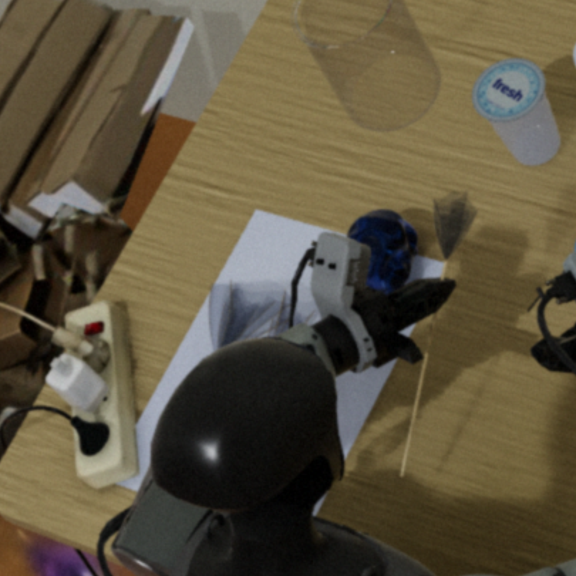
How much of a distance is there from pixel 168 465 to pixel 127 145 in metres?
1.294

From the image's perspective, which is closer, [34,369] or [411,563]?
[411,563]

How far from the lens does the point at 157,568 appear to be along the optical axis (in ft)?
6.567

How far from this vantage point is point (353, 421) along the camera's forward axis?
2.370m

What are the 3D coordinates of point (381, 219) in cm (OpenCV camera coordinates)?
(8.7, -6.3, 238.6)

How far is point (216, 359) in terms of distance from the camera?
5.980ft

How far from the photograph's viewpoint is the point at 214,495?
1.782 meters

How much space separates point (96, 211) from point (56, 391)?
644mm

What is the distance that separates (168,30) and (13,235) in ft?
1.112

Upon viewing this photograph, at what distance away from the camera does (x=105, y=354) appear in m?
2.463

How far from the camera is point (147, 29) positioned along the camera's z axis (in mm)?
3094

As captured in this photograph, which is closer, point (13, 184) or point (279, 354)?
point (279, 354)

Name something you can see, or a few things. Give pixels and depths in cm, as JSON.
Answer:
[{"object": "clear jar", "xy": [400, 73], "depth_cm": 245.7}, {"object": "black plug", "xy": [87, 434], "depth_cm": 240.6}, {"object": "cream power strip", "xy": [114, 468], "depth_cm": 241.1}, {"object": "sealed plastic cup", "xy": [524, 93], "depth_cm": 236.9}]

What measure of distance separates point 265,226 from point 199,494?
76.2 centimetres

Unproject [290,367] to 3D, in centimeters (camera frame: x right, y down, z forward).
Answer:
(0.2, 5.6, 181.2)

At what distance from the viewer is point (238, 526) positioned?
6.175 feet

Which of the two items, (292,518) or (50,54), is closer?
(292,518)

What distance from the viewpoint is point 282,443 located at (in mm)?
1786
